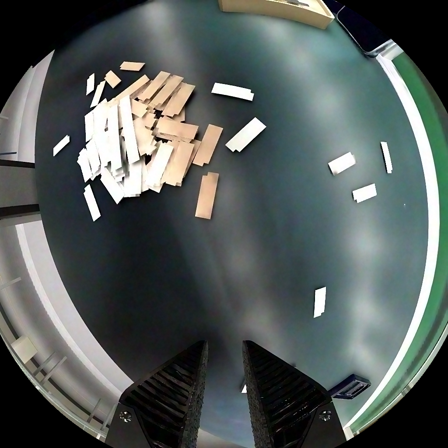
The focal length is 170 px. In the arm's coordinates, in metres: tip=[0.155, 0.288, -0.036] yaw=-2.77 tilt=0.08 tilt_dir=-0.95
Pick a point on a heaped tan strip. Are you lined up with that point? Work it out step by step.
Heaped tan strip: at (183, 89)
Spot straight below the gripper: (225, 324)
Offset right in the picture ~ -0.022 m
Offset up in the picture ~ 0.139 m
Picture right, in the arm's axes = (cos(yaw), sin(yaw)) = (cos(-2.77), sin(-2.77)) = (-0.932, -0.363)
Picture up, in the arm's axes = (-sin(yaw), cos(yaw)) = (0.363, -0.932)
Move = offset right * picture right + offset up * picture up = -0.022 * (-0.932, -0.363) + 0.139 * (0.363, -0.932) = (0.071, -0.122) m
Target = tip + move = (0.155, 0.288) + (0.071, -0.122) = (0.226, 0.166) m
Distance to move = sqrt(0.071**2 + (-0.122)**2) = 0.141 m
Lined up (within 0.02 m)? 0.141 >= 0.02, so no
